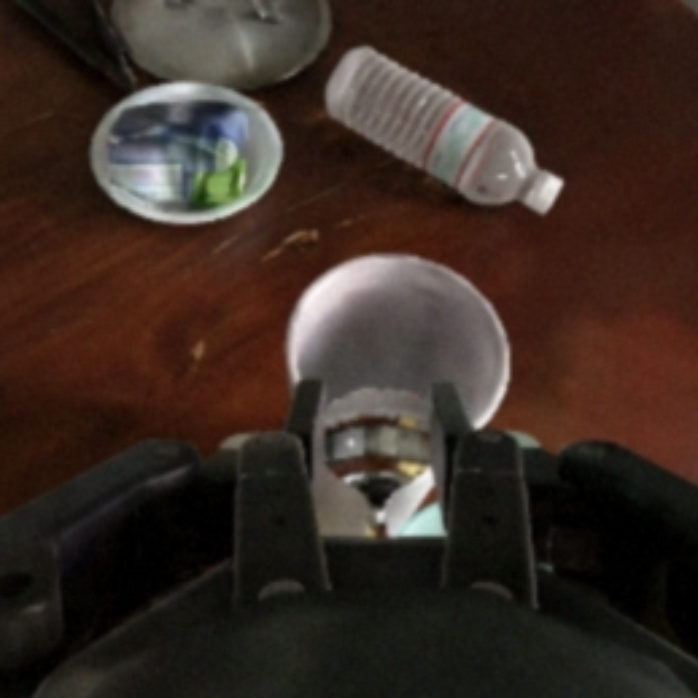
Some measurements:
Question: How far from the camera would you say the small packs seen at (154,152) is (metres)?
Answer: 0.536

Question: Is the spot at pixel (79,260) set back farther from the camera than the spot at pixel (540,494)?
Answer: yes

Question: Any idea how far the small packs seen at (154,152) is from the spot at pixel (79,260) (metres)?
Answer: 0.097

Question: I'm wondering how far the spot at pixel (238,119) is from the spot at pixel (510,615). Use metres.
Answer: 0.553

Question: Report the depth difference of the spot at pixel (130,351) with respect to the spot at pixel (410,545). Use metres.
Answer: 0.414

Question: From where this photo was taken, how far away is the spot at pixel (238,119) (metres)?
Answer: 0.577

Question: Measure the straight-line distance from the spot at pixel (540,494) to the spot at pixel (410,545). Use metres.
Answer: 0.035

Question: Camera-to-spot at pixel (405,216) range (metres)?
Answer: 0.614

